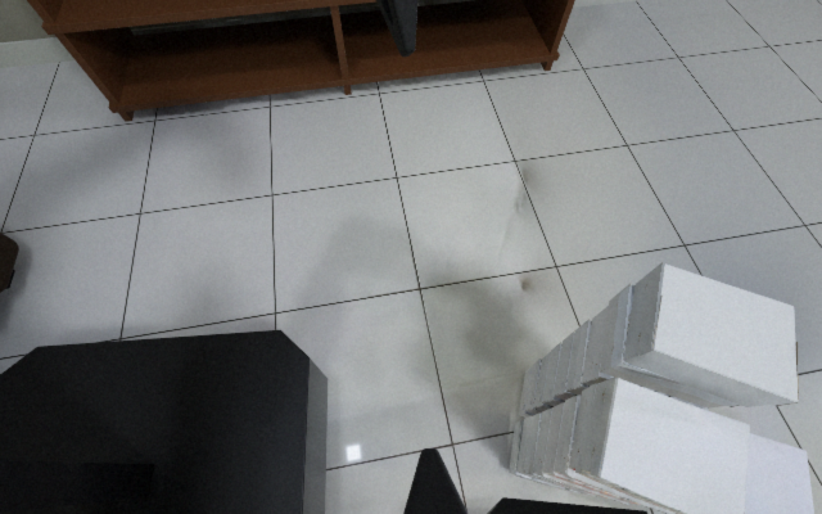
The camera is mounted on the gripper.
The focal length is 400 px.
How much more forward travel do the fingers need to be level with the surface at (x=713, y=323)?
approximately 28.5 cm
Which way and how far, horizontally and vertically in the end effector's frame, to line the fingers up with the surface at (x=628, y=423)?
right: 23.7 cm / down: 23.5 cm
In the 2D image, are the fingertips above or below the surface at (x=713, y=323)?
below
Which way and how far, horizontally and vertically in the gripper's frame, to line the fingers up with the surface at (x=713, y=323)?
right: 32.0 cm / down: 12.4 cm
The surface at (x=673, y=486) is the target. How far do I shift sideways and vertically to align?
right: 26.9 cm / down: 27.6 cm
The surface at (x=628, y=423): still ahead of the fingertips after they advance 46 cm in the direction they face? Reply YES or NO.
NO
